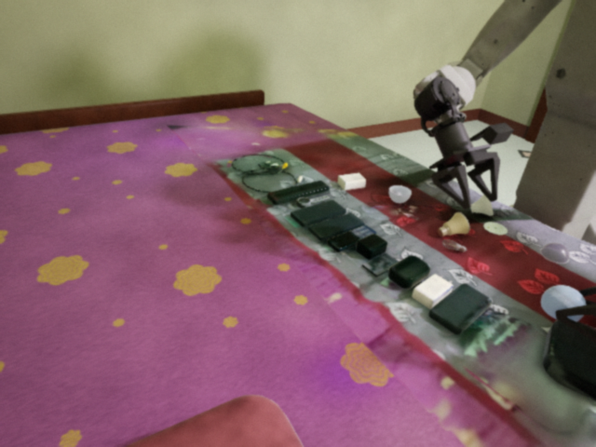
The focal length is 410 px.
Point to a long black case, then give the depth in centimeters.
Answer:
(320, 187), 112.7 centimeters

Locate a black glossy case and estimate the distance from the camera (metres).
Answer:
(413, 264), 0.846 metres

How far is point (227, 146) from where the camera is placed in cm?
137.3

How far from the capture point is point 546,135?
1168 mm

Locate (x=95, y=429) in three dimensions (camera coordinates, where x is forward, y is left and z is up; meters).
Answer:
(0.555, 0.271, -0.276)

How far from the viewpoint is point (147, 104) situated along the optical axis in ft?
5.11

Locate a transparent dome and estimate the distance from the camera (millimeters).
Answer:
(561, 253), 922 millimeters

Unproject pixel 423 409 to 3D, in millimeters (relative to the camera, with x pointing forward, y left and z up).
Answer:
(604, -183, -271)

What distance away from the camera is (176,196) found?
3.559 feet

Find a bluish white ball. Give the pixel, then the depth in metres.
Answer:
[558,302], 0.641 metres

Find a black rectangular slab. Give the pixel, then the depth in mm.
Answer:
(319, 211), 1030 mm

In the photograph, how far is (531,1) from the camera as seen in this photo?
1.07m

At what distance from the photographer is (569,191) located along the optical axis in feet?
3.76

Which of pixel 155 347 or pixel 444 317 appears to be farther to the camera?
pixel 444 317

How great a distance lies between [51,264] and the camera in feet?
2.73

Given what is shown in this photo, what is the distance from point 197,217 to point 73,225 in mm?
278

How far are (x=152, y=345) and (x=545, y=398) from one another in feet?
2.03

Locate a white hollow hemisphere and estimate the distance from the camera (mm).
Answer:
(396, 193), 1136 mm

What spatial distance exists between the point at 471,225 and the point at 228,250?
607mm

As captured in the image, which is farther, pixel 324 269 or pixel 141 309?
pixel 324 269

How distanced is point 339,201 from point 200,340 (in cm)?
56.2

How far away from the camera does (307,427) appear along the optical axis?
1.874 ft
